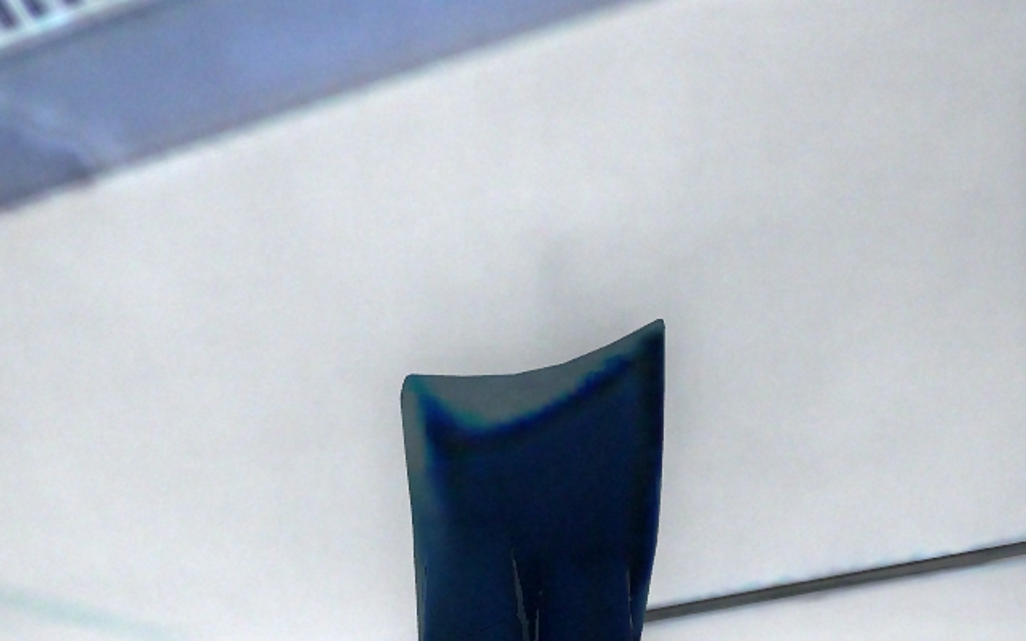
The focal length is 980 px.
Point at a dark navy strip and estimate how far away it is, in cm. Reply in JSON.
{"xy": [555, 471], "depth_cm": 8.6}
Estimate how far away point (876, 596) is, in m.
0.129
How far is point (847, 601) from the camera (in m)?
0.130
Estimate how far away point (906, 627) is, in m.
0.133
